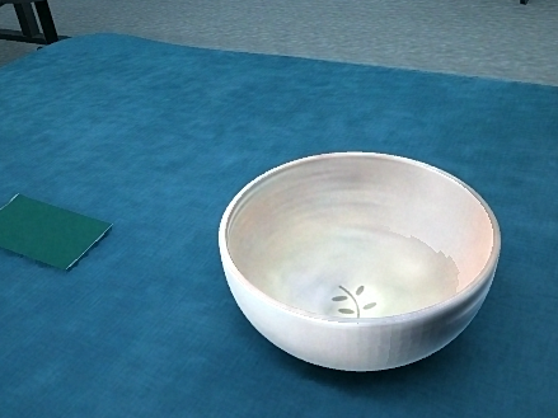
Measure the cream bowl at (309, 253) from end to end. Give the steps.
True span ≈ 10.4 cm
Opposite edges: (222, 261), (496, 261)
Apparent span = 496 − 222 = 274 px
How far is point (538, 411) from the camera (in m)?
0.218
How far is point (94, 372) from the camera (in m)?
0.254
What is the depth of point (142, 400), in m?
0.239
